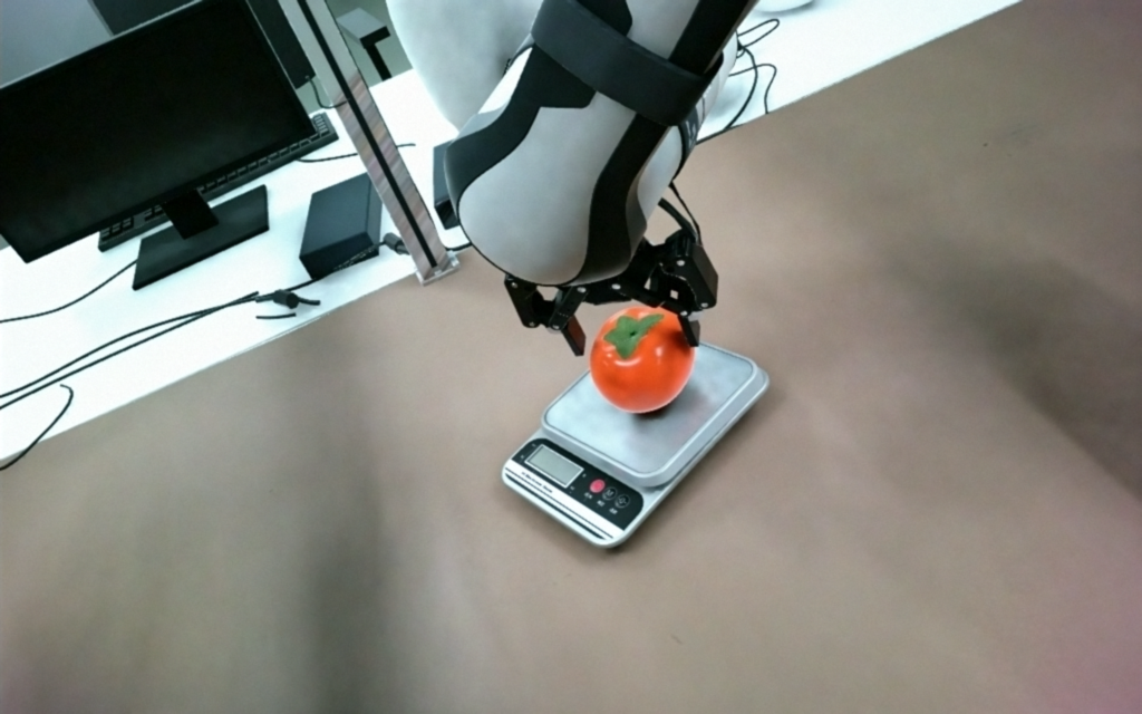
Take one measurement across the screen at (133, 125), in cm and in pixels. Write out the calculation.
Real size ≈ 32.0 cm
Edge pixels: (98, 43), (194, 264)
Apparent size = √((194 − 98)² + (264 − 43)²) = 241 px
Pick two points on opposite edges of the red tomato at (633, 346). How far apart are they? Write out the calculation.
Real size ≈ 8.6 cm
Edge pixels: (615, 313), (665, 404)
Apparent size = √((665 − 615)² + (404 − 313)²) = 104 px
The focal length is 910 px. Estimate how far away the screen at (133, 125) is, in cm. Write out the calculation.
Depth = focal length × real size / apparent size = 910 × 32.0 / 241 = 120.8 cm
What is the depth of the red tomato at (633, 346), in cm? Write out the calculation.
Depth = focal length × real size / apparent size = 910 × 8.6 / 104 = 75.2 cm
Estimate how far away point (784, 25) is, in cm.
132.1
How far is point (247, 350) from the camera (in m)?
1.10
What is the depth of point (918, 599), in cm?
58.0
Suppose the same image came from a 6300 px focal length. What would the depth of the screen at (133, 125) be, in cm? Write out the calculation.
Depth = focal length × real size / apparent size = 6300 × 32.0 / 241 = 836.5 cm
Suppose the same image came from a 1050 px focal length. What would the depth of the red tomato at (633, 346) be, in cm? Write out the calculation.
Depth = focal length × real size / apparent size = 1050 × 8.6 / 104 = 86.8 cm
